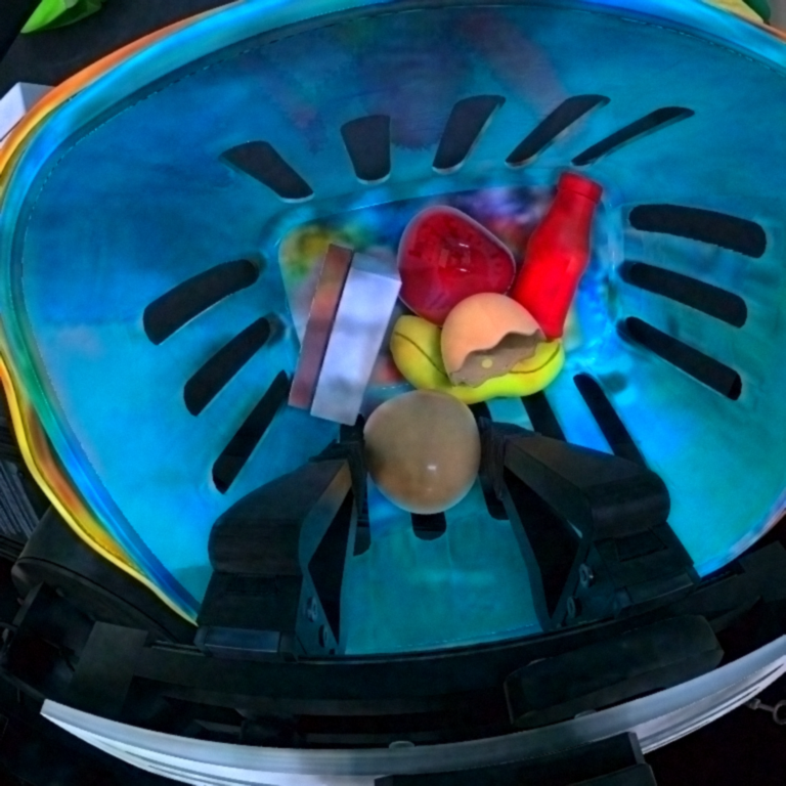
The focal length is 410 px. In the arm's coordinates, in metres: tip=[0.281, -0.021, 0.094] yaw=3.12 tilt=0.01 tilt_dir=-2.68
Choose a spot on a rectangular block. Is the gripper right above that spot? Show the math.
Rectangular block: at (305, 380)
Going straight down, the gripper lands at: (412, 377)
Gap right in the image ~ -0.047 m
Gap up in the image ~ 0.006 m
Image right, in the arm's axes = (cos(yaw), sin(yaw)) = (cos(3.12), sin(3.12)) = (-1.000, 0.022)
Image up, in the arm's axes = (-sin(yaw), cos(yaw)) = (-0.022, -1.000)
Move = gap right * image right + gap up * image up = -0.047 * (-1.000, 0.022) + 0.006 * (-0.022, -1.000) = (0.047, -0.007) m
Goal = tip + move = (0.281, -0.021) + (0.047, -0.007) = (0.328, -0.028) m
Distance to move = sqrt(0.047**2 + (-0.007)**2) = 0.048 m
Lined up (within 0.02 m)? 0.048 >= 0.02, so no
